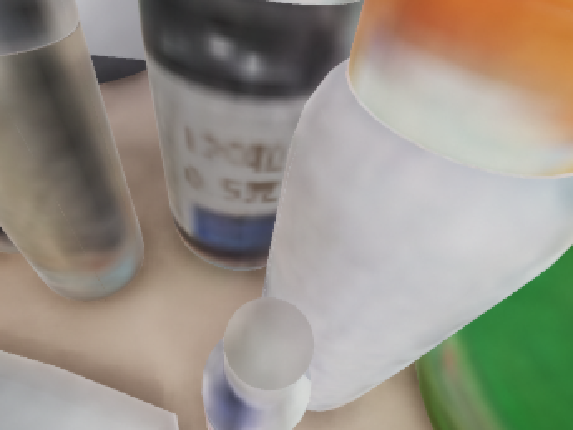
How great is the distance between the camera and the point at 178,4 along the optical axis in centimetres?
6.0

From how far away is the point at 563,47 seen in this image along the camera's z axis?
0.074 ft

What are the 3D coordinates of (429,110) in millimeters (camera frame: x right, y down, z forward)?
(14, -10, 30)

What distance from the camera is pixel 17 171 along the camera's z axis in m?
0.07

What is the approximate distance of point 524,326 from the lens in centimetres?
7.0

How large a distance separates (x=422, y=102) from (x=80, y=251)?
0.308 feet

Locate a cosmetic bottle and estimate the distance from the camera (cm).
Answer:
(48, 110), 6.0 cm

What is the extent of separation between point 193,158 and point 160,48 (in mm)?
27

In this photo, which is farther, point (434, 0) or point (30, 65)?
point (30, 65)

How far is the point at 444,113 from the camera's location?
0.03m

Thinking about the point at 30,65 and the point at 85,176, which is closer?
the point at 30,65

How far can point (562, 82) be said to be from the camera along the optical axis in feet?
0.08

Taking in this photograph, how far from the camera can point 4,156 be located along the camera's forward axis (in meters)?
0.06

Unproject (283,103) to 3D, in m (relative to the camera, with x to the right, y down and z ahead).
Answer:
(-0.001, -0.026, 0.071)

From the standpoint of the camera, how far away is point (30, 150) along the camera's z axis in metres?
0.06

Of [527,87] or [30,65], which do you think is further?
[30,65]

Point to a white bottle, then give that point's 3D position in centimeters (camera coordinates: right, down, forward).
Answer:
[377,213], at (1.0, 0.0, 3.5)

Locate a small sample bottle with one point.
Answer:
(249, 377)

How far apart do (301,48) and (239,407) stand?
6.8 cm
